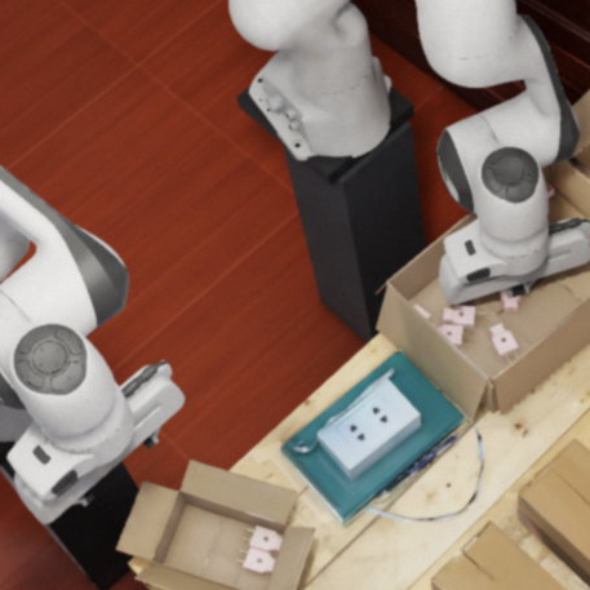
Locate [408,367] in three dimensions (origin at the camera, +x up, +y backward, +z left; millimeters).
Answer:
(-96, -2045, -151)

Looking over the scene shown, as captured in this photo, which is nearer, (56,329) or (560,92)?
(56,329)

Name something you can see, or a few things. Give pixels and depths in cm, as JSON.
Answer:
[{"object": "white socket panel", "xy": [359, 426], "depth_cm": 197.3}, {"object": "teal rectangular slab", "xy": [338, 488], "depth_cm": 197.8}, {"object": "small open cardboard box", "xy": [214, 519], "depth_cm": 199.2}]

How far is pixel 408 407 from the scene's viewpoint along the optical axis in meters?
1.98

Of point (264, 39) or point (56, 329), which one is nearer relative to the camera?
point (56, 329)

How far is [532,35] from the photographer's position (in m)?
1.74

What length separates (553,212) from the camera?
2135mm

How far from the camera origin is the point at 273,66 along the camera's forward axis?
2.21 meters

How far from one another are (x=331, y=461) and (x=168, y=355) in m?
0.81

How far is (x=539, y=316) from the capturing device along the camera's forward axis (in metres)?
2.07

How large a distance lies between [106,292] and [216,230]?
1.34 metres

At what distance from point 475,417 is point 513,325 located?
0.14m

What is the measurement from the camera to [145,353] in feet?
9.06

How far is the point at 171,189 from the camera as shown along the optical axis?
2925 mm

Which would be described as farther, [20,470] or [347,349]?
[347,349]

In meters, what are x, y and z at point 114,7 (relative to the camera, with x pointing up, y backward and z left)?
(0.596, -3.163, 0.374)

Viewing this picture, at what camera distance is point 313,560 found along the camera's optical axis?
1.95m

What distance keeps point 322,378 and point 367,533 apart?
0.75 m
